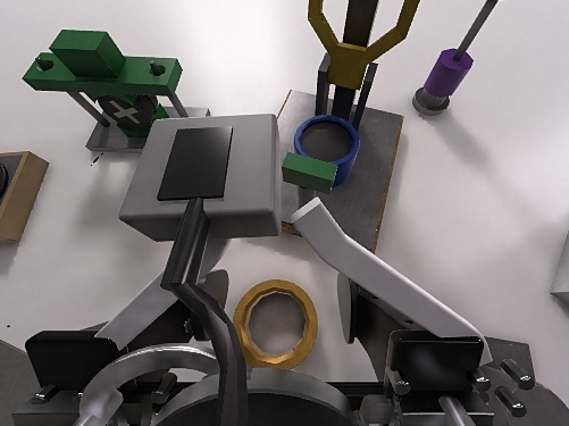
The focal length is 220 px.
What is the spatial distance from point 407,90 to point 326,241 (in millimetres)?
350

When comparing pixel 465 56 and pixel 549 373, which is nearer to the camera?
pixel 549 373

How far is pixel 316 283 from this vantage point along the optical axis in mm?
211

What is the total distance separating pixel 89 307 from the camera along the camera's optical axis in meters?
0.221

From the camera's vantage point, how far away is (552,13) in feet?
1.187

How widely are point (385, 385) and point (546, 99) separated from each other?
0.450 metres

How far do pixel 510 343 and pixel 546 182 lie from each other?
7.77 inches

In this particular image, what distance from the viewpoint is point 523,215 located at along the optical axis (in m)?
0.221

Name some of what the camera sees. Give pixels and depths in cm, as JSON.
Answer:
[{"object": "collar", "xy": [262, 287], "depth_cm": 19.2}]

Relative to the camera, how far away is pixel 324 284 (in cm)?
21.0

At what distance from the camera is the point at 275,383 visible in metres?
0.045

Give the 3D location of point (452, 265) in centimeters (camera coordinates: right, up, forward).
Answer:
(17.2, -5.4, 20.7)

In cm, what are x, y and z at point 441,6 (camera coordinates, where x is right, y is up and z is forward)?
(28.1, 36.2, 38.7)

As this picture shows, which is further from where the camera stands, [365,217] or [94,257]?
[94,257]

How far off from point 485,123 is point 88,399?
42.3 centimetres

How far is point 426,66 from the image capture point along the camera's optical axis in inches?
12.88

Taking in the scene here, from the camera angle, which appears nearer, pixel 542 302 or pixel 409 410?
pixel 409 410

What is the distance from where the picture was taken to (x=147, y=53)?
377 mm
